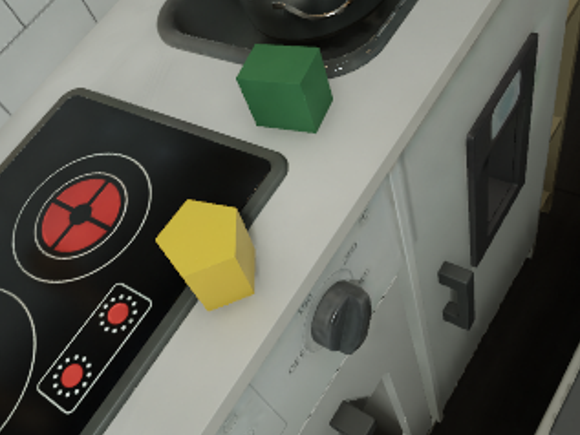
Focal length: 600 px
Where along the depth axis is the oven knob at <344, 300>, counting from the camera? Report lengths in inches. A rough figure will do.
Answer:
13 inches.
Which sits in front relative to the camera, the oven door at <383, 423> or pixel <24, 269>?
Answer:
Pixel <24, 269>.
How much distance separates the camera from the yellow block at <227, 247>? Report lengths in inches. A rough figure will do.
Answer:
10 inches.
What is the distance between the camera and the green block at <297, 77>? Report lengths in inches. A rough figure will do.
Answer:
12 inches.
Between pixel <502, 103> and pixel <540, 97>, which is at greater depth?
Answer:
Pixel <540, 97>.
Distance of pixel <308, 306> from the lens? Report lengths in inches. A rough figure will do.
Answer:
13 inches.
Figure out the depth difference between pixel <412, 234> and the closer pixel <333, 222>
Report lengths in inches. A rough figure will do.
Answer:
4 inches.
